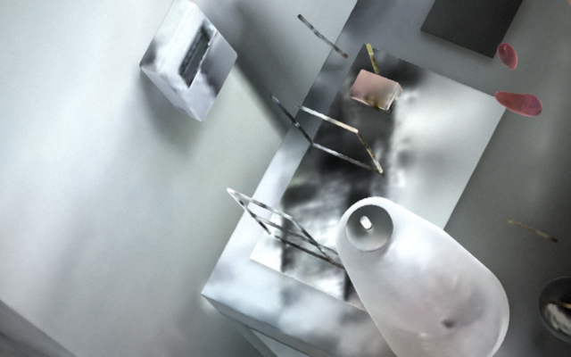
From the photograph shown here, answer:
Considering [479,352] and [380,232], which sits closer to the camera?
[380,232]

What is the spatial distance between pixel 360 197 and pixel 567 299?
0.712ft

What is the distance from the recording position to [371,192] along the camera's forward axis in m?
1.815

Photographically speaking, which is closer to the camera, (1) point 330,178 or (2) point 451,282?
(2) point 451,282

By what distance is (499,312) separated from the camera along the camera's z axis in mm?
1730

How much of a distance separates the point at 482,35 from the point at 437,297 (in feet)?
0.943

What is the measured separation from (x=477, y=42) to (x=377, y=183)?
0.147 metres

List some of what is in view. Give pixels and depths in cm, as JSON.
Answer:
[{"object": "thin metallic rods", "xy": [299, 226], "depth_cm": 172.0}, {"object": "small pink block", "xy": [379, 94], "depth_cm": 182.5}]

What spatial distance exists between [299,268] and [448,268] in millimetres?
198

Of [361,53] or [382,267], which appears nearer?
[382,267]

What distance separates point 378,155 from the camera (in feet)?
5.985

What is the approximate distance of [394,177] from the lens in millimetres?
1814

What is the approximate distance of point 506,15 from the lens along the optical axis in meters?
1.834

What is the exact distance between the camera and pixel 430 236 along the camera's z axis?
163.3cm

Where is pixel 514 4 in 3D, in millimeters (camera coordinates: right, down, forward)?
(193, -146, 1835)

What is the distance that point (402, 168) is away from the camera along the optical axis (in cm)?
181.5

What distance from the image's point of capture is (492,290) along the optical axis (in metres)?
1.720

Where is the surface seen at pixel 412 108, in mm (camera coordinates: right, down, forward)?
(107, -59, 1831)
